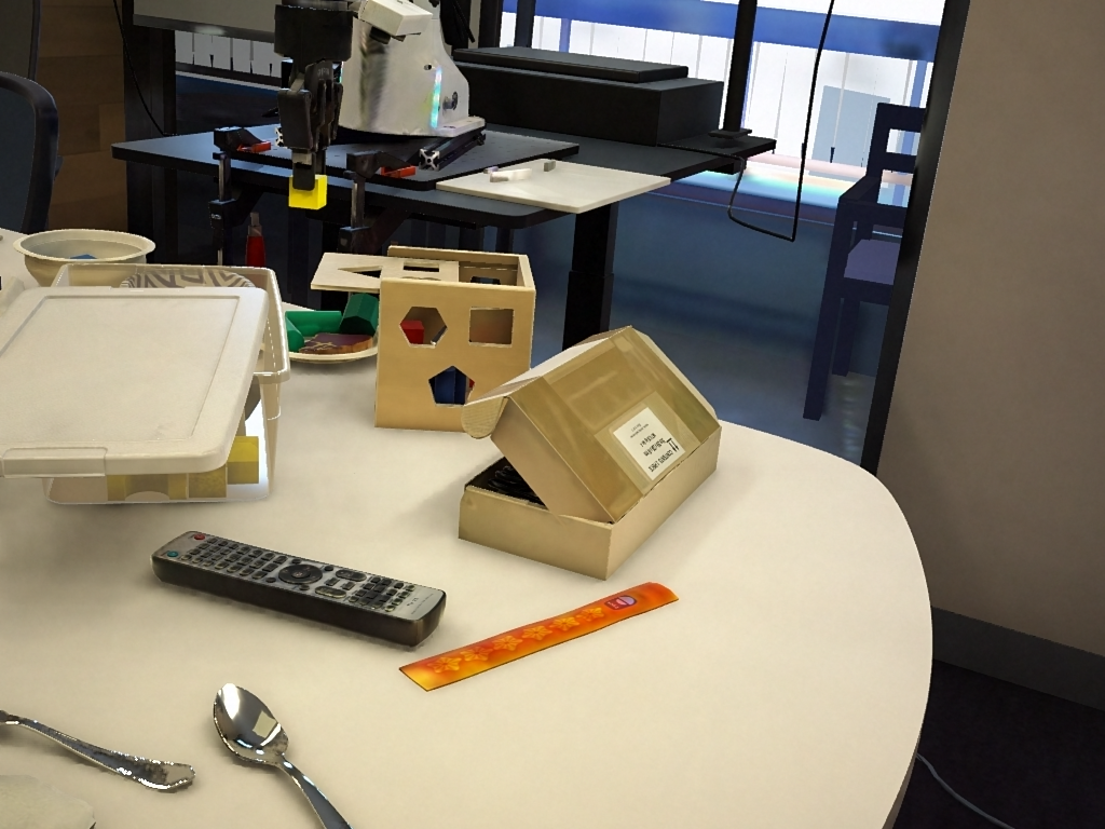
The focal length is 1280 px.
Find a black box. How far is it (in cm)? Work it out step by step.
Pixel: (502, 94)
Opposite edges: (580, 136), (586, 77)
Span in the image = √((586 - 580)² + (136 - 77)²) = 59 px
Real span ≈ 9.4 cm
Depth = focal length × real span / span in the image = 1280 × 9.4 / 59 = 203.9 cm
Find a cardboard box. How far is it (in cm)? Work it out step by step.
Pixel: (600, 411)
Opposite edges: (501, 385), (651, 535)
Span in the image = √((651 - 501)² + (535 - 385)²) = 212 px
Real span ≈ 16.8 cm
Depth = focal length × real span / span in the image = 1280 × 16.8 / 212 = 101.4 cm
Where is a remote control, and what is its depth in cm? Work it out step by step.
Pixel: (253, 583)
Opposite edges: (152, 553), (440, 622)
Span in the image = √((440 - 152)² + (622 - 553)²) = 296 px
Real span ≈ 20.7 cm
Depth = focal length × real span / span in the image = 1280 × 20.7 / 296 = 89.5 cm
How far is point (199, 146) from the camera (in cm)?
169.7
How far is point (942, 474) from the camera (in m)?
2.287
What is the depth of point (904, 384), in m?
2.275
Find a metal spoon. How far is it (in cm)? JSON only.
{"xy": [233, 712], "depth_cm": 72.1}
